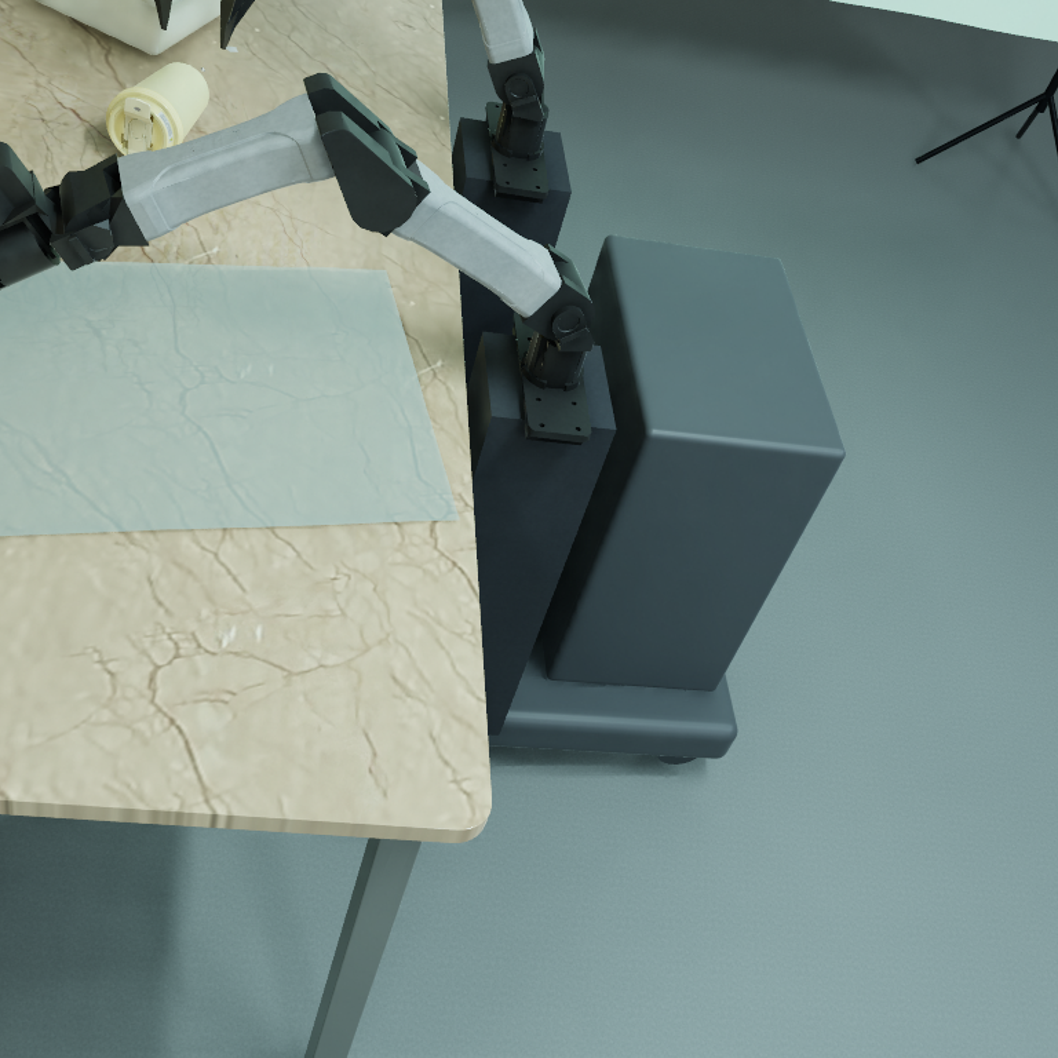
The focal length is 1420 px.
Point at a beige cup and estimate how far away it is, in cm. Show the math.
Pixel: (190, 81)
Endpoints: (159, 70), (199, 114)
Size in the image = √((199 - 159)² + (114 - 70)²) = 59 px
Actual size ≈ 6.7 cm
Depth = focal length × actual size / size in the image = 1420 × 6.7 / 59 = 161.3 cm
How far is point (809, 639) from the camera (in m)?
2.431
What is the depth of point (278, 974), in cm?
182.4
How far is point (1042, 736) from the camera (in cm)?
240.1
